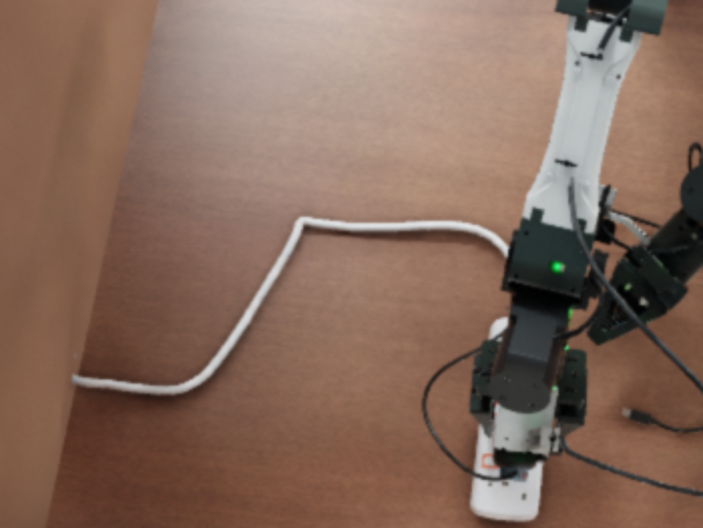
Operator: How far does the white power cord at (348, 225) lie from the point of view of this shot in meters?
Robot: 1.81 meters
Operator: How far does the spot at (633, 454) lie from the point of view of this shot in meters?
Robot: 1.73 meters
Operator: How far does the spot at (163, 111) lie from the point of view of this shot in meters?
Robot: 1.87 meters
